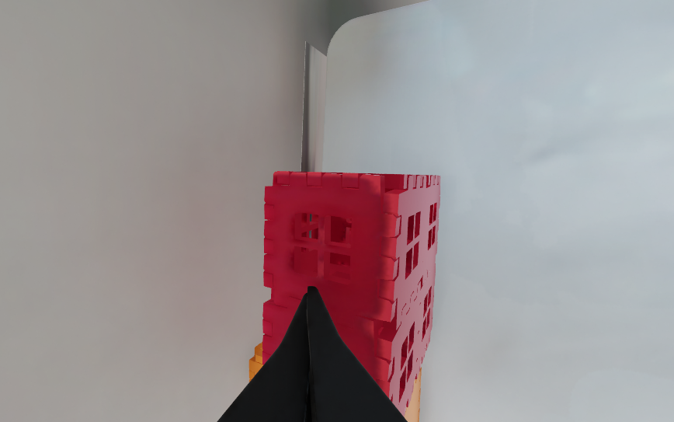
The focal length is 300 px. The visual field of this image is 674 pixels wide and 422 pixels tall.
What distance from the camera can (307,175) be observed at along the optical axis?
10.7 cm

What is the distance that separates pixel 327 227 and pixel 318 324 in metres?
0.037

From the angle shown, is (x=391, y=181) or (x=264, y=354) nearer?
(x=391, y=181)

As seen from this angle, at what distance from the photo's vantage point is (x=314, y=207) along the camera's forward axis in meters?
0.106

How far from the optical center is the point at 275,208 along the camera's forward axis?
4.47 inches

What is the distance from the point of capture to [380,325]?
0.106 m

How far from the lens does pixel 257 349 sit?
197 millimetres

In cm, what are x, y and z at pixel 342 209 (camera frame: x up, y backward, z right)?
(0.1, -10.1, 0.2)

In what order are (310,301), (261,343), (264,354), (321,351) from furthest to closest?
(261,343) > (264,354) > (310,301) > (321,351)

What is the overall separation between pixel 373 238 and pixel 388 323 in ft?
0.102

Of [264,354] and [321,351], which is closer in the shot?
[321,351]

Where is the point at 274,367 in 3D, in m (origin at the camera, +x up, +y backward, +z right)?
(-0.034, -0.065, -0.014)

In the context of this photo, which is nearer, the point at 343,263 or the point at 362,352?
the point at 362,352

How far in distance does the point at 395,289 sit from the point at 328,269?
2.5 cm

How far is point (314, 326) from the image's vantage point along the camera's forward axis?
0.255 ft

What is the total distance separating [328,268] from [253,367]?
126mm

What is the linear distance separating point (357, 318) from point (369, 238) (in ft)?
0.092

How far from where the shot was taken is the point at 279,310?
0.385 ft

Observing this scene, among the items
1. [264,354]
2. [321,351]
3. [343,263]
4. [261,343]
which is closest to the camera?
[321,351]

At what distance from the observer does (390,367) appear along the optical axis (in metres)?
0.103

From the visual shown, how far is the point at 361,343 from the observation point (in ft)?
0.338

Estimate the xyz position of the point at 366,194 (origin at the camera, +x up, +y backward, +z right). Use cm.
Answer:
(0.5, -9.7, 1.0)
